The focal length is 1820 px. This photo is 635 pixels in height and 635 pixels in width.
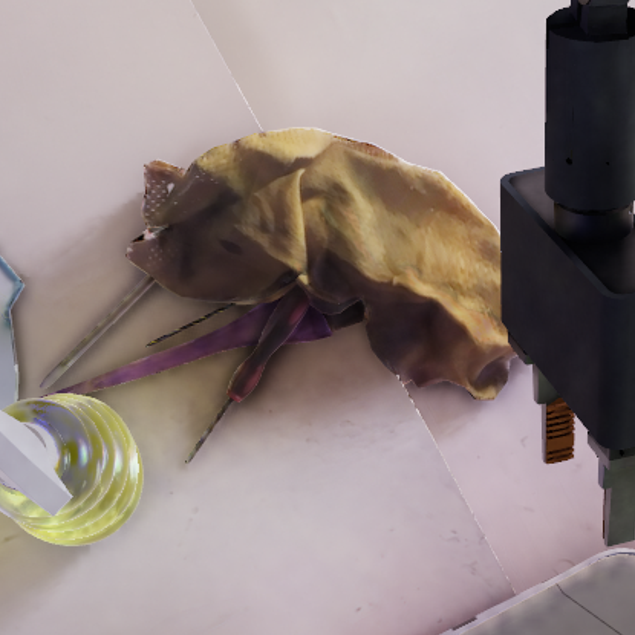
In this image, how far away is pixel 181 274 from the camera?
1.04 metres

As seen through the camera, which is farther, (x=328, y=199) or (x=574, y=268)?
(x=328, y=199)

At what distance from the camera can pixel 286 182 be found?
101.7 centimetres

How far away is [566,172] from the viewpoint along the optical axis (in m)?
0.84

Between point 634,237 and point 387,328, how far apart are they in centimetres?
22.1

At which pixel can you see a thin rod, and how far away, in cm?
[120,306], 105.2 cm

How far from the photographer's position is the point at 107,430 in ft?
3.16

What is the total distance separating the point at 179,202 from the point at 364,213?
0.342 ft

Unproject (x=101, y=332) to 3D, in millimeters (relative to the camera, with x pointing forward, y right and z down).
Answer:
(1052, -125, 9)

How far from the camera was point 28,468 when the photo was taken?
2.755 ft

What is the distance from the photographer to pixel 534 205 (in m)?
0.90

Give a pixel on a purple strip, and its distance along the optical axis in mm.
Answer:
(225, 337), 1053 mm

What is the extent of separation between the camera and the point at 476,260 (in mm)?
1051

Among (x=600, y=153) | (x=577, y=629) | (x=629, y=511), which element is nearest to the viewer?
(x=600, y=153)

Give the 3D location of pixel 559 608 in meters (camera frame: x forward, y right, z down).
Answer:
(1.000, 0.133, 0.160)

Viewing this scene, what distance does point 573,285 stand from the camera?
2.794ft

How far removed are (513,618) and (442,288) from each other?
0.19 m

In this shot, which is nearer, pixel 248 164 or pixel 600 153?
pixel 600 153

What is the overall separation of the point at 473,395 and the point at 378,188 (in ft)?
0.46
